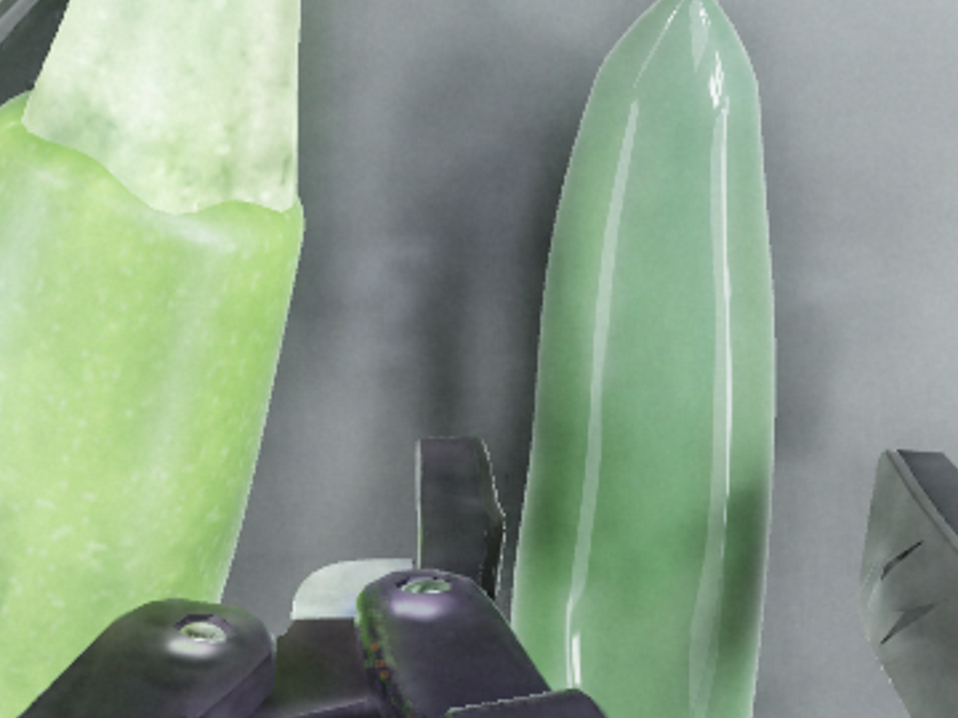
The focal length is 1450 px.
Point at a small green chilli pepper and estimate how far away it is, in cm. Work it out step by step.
Location: (647, 293)
Edges: (535, 393), (774, 418)
Size in pixels = √((774 − 535)² + (418 − 393)²) = 240 px
Actual size ≈ 2.8 cm
Depth = focal length × actual size / size in pixels = 1450 × 2.8 / 240 = 16.9 cm
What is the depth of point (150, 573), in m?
0.156
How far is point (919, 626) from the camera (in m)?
0.147
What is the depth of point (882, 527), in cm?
16.2
